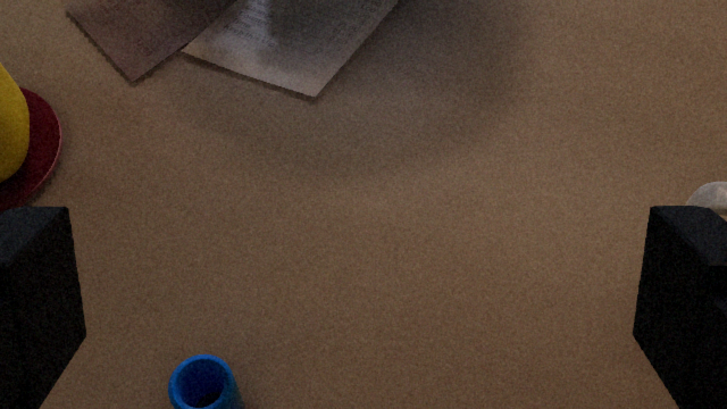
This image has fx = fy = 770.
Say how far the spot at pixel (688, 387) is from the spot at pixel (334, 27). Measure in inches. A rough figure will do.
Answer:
16in.
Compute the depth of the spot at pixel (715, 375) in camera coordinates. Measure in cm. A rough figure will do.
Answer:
8cm.
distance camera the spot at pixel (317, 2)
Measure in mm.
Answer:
467mm.
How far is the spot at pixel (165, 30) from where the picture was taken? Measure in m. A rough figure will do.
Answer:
0.45m.
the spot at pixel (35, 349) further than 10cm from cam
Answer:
Nope.
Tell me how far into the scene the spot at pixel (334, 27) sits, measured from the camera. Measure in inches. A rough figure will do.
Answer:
18in.
